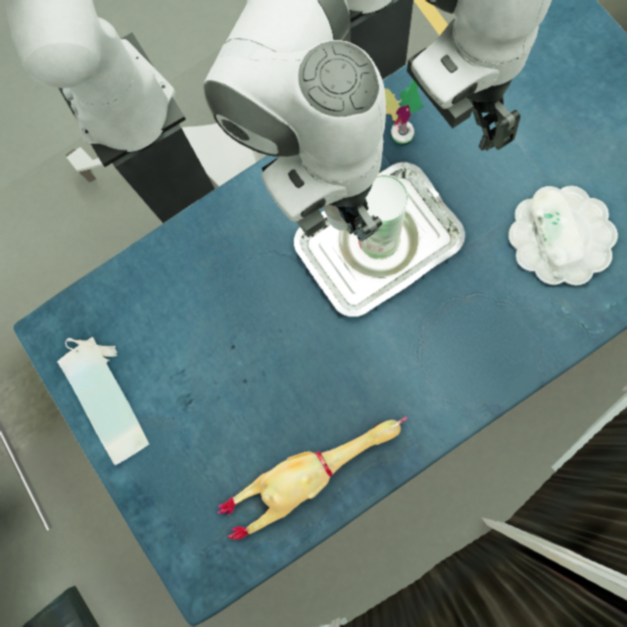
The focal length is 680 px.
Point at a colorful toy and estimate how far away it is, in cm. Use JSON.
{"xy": [409, 107], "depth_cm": 109.6}
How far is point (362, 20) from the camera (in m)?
1.25
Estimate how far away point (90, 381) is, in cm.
114.5
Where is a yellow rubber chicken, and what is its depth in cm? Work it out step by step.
Position in the image: (274, 486)
Endpoints: (301, 453), (324, 487)
Size in pixels = √((324 − 301)² + (487 − 453)²) = 41 px
Real size ≈ 6.2 cm
Depth = focal length × real size ÷ size in pixels = 680 × 6.2 ÷ 41 = 102.8 cm
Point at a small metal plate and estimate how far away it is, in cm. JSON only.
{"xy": [364, 264], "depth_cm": 115.4}
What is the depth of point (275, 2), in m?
0.64
